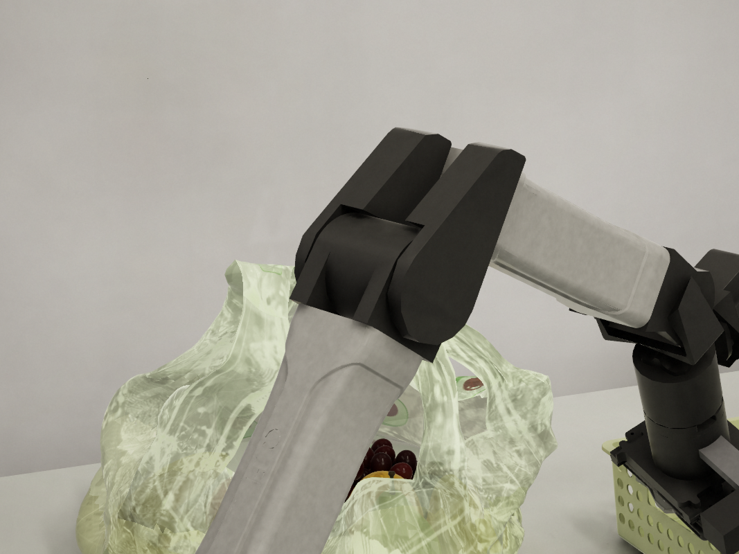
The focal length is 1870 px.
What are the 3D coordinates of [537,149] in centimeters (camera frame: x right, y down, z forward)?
(16.5, -12.6, 183.8)

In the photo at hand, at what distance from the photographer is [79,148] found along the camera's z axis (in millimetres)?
1673

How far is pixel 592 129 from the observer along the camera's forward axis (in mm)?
1855

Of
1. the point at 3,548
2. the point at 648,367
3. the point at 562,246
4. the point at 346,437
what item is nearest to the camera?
the point at 346,437

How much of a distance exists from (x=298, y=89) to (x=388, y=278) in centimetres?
72.5

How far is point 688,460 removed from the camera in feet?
4.310

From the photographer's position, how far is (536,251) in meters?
1.129

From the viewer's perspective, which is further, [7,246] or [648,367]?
[7,246]

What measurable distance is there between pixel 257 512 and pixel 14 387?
72.8 centimetres

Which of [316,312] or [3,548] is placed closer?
[316,312]

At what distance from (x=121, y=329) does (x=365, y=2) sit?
1.239 ft

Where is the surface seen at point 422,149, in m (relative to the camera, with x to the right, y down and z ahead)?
(0.031, -0.075, 1.101)

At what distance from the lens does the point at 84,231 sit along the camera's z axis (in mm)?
1694

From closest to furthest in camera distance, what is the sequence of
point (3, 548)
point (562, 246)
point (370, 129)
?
point (562, 246) → point (3, 548) → point (370, 129)

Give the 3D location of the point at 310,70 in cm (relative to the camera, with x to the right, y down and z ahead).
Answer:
(-5.5, -19.2, 173.2)

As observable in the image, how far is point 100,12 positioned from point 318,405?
0.717 meters

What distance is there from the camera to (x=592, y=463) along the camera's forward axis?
1706 millimetres

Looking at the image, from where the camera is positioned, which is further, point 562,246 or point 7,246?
point 7,246

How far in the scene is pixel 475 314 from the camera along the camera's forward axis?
1861 mm

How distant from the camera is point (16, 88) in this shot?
1640 mm

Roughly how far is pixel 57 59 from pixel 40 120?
56 mm

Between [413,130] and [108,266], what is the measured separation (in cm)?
65.7

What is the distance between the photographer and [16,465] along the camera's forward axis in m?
1.728
